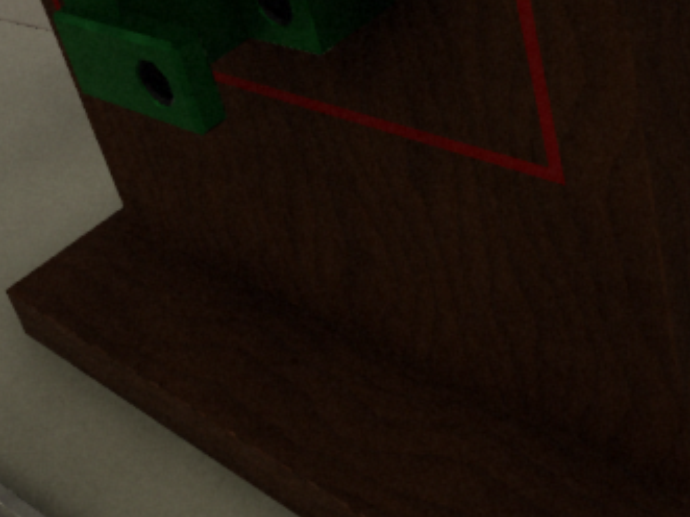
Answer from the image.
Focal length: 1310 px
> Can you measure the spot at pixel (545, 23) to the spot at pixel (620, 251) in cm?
3.9 centimeters
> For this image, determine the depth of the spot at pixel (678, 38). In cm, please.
19.2 centimeters
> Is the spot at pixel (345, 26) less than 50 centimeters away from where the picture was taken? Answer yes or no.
yes
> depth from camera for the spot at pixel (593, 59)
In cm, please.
19.0 centimeters
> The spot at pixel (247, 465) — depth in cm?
27.5 centimeters
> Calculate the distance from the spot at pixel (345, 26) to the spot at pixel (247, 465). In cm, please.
10.6 centimeters
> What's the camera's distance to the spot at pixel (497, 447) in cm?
25.3 centimeters
